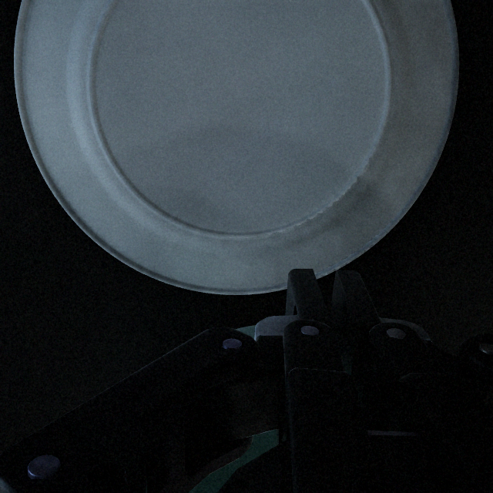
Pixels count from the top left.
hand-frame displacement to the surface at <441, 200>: 74 mm to the right, 3 mm up, 99 mm forward
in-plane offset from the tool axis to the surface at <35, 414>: 133 mm to the left, 111 mm down
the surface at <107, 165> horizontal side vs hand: left
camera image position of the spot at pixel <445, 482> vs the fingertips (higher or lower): lower
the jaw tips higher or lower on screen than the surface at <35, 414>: higher
